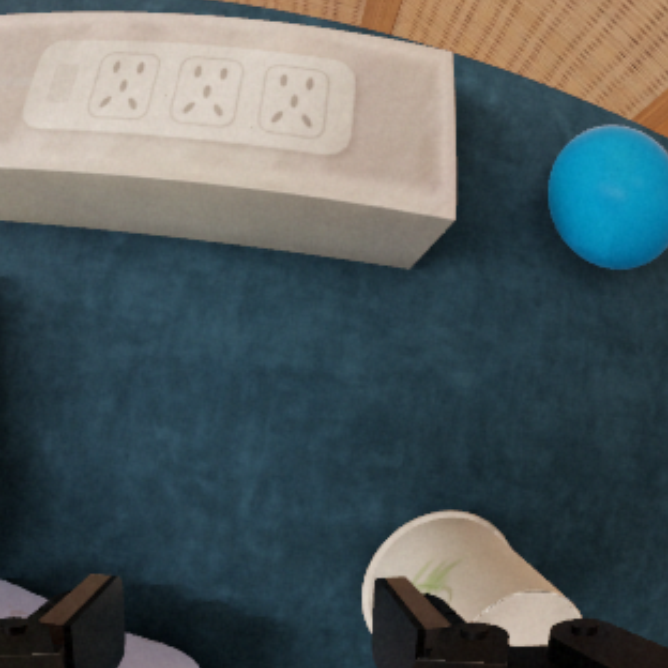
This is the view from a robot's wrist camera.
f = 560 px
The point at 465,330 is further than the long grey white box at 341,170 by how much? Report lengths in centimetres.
6.0 cm.
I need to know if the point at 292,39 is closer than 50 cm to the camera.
Yep.
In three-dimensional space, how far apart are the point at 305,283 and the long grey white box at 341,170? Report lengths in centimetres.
6.6 cm.
